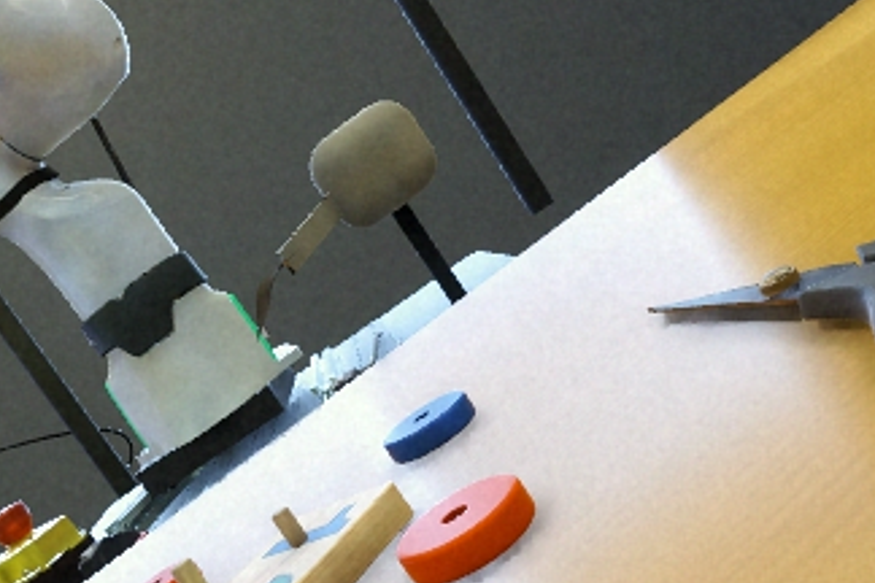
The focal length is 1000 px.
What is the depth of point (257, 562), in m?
0.33
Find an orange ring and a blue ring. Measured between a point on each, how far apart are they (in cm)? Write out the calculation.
Orange ring: pixel (509, 508), depth ≈ 24.3 cm
Blue ring: pixel (455, 408), depth ≈ 36.8 cm
Offset across the image ≈ 2.8 cm
Depth offset = 36.8 - 24.3 = 12.5 cm
Straight-line distance = √(offset across the image² + depth offset²) = √(2.8² + 12.5²) = 12.8 cm
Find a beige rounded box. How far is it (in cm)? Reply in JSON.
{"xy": [352, 165], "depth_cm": 83.0}
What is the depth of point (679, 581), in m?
0.18
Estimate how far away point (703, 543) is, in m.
0.19
